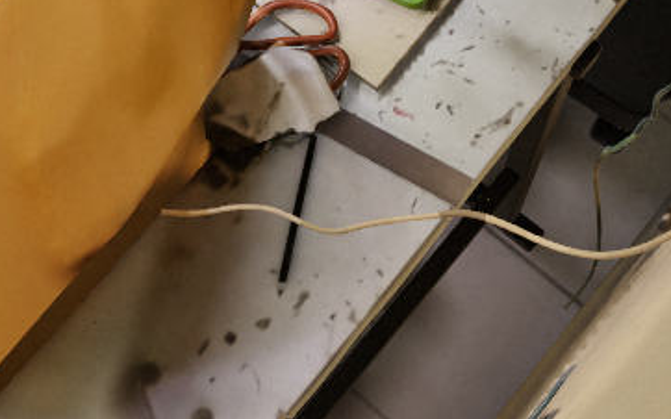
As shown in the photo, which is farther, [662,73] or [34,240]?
[662,73]

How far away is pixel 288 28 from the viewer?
3.663ft

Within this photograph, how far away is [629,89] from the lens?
1541mm

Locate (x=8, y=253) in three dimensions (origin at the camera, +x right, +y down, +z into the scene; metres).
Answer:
(-0.232, 0.031, 0.869)

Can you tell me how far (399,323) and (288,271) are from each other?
0.436 meters

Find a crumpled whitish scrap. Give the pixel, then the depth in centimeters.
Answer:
(265, 104), 108.1 centimeters

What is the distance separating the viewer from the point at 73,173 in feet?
2.863

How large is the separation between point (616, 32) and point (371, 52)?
0.574m

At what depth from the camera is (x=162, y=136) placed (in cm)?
88.9

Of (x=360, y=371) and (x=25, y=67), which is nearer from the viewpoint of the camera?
(x=25, y=67)

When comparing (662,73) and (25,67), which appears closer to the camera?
(25,67)

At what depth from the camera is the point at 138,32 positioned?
0.875 meters

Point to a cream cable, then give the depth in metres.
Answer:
(560, 247), 0.803 metres

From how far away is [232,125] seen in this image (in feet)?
3.555

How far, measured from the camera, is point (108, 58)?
2.857 feet

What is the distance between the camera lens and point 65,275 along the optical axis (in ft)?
2.863

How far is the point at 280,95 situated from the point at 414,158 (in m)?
0.131

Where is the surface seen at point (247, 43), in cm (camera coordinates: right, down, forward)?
(-7.9, -14.9, 109.0)

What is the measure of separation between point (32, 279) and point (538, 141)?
67.7 centimetres
